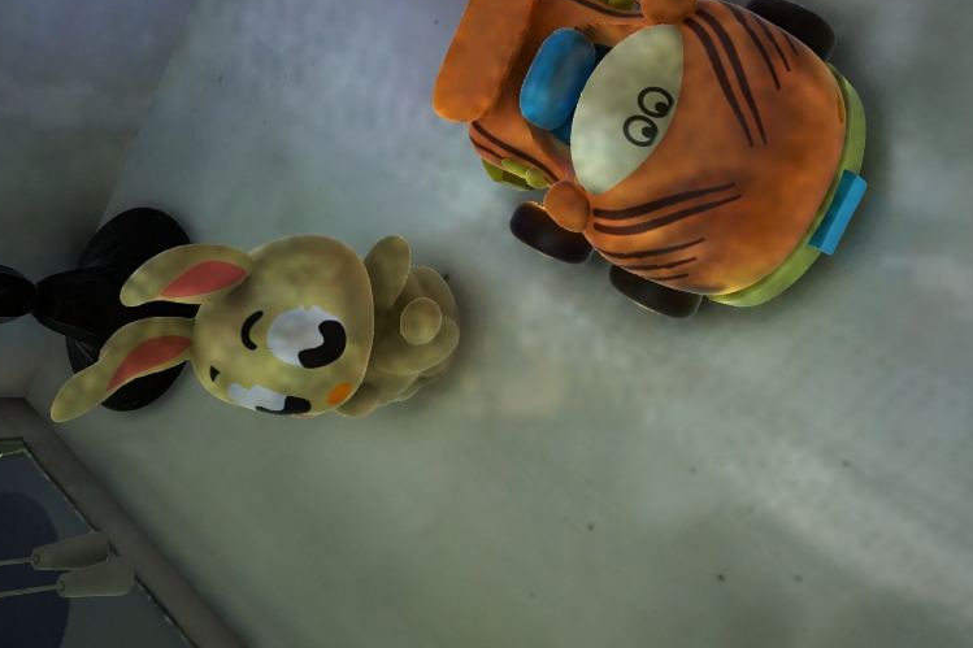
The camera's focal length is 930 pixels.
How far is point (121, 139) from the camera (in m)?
0.453
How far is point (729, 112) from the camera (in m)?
0.240
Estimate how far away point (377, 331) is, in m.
0.305
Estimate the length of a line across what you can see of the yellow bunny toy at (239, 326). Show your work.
True size ≈ 11.0 cm
Opposite edges: (119, 328), (459, 323)
Apparent size = sqrt((459 - 119)^2 + (328 - 323)^2) = 340 px
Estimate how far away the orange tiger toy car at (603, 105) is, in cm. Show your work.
True size ≈ 12.6 cm
Opposite edges: (452, 41), (853, 211)
Apparent size = sqrt((853 - 452)^2 + (211 - 41)^2) = 436 px
Depth = focal length * true size / apparent size = 930 * 12.6 / 436 = 26.9 cm
